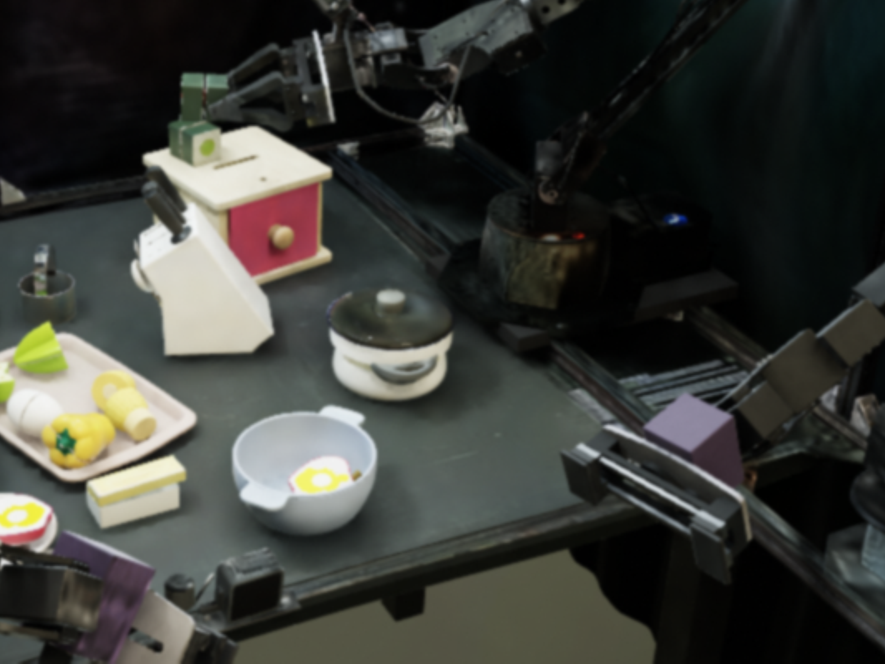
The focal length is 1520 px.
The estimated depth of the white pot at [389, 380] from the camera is 1.40 metres.
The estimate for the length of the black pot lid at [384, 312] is 0.12 metres.
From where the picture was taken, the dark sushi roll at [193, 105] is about 1.46 metres away.
